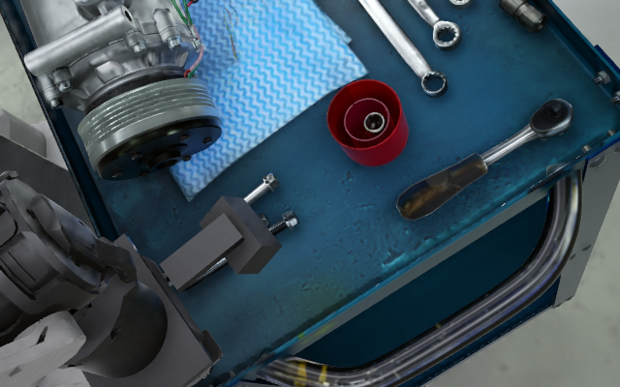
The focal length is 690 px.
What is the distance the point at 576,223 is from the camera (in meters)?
0.468

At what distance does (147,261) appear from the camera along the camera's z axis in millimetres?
447

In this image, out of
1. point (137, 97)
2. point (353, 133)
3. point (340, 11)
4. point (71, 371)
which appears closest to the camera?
point (137, 97)

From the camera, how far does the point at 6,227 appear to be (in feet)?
0.893

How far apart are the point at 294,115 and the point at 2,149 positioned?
0.540 meters

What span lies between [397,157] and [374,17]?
0.404ft

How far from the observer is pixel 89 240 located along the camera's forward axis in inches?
12.29

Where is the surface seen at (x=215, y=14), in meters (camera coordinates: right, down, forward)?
(-0.085, -0.160, 0.621)

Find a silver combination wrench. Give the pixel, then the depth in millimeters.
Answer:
(389, 32), 564 millimeters

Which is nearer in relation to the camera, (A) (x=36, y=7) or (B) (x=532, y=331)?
(A) (x=36, y=7)

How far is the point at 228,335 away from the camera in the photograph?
534 millimetres

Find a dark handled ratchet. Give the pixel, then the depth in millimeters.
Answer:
(438, 190), 496 millimeters

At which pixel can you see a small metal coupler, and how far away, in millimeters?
(520, 13), 528 millimeters

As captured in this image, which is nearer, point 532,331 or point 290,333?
point 290,333

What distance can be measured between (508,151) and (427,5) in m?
0.145

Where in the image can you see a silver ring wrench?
(429, 13)

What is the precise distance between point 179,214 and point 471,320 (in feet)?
0.831

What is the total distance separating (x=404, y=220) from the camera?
1.708 feet

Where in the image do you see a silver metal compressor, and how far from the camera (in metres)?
(143, 101), 0.494 metres

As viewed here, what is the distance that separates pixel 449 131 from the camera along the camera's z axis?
0.531m

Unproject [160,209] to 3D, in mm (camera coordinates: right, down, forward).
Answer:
(-126, 13, 585)

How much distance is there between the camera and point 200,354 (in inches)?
15.56
